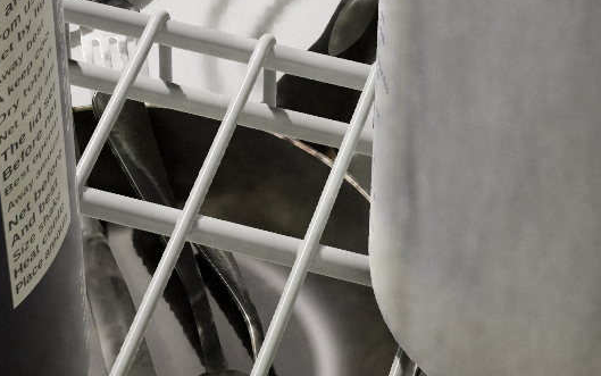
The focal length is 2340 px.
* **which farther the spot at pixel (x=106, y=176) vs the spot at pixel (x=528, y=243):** the spot at pixel (x=106, y=176)
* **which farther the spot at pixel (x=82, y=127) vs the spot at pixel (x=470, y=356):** the spot at pixel (x=82, y=127)
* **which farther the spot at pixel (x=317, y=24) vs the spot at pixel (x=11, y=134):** the spot at pixel (x=317, y=24)
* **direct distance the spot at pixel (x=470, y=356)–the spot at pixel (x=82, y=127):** 45.6 centimetres
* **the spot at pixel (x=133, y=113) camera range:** 86.3 centimetres
